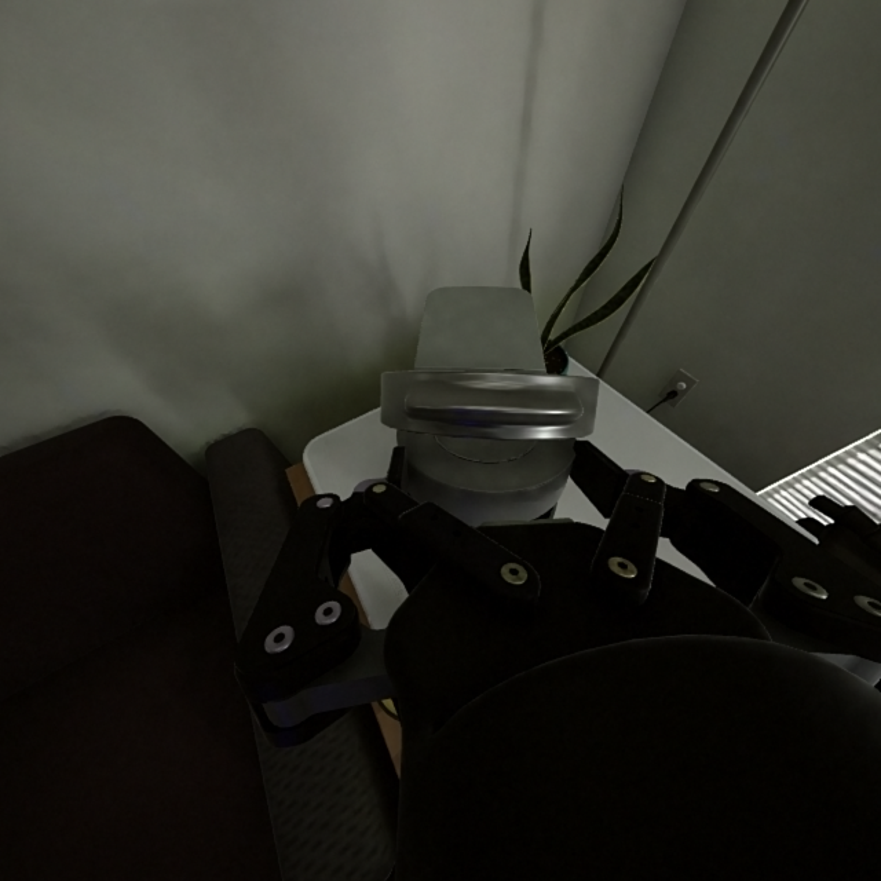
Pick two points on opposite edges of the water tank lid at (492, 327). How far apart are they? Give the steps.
Real span ~ 10.9 cm
Edge pixels: (421, 326), (538, 329)
Span in the image = sqrt((538 - 421)**2 + (329 - 326)**2) = 117 px
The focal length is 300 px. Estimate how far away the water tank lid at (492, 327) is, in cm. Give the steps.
Distance from the camera = focal length * real span / span in the image = 300 * 10.9 / 117 = 27.9 cm
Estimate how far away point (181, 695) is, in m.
0.55
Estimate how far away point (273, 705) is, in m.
0.06
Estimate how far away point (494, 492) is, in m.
0.13
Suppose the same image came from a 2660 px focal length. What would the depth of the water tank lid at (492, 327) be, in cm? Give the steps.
Distance from the camera = focal length * real span / span in the image = 2660 * 10.9 / 117 = 247.8 cm
